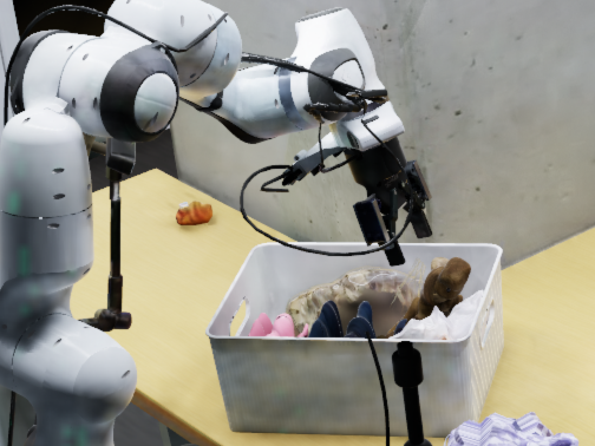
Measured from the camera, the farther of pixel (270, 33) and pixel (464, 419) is pixel (270, 33).
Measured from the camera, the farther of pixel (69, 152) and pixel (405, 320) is pixel (405, 320).
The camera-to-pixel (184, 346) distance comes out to 3.48 m.
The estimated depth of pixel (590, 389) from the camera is 3.20 m.
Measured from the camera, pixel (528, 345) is 3.34 m away.
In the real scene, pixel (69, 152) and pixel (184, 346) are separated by 0.99 m, point to point.
